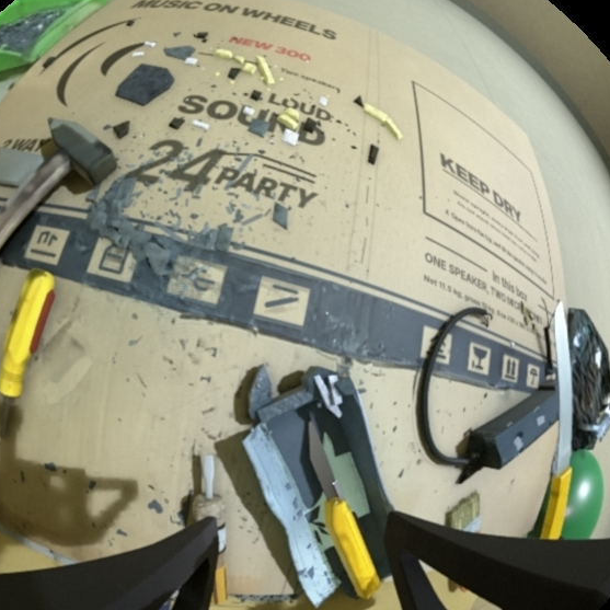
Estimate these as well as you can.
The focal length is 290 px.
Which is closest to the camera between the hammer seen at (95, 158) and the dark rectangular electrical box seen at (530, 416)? the hammer
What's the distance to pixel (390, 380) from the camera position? 27.6 cm
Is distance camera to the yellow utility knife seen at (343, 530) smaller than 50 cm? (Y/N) Y
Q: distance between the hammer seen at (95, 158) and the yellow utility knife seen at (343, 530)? 40.6 cm
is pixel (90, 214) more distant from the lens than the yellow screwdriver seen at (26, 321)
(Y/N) Y
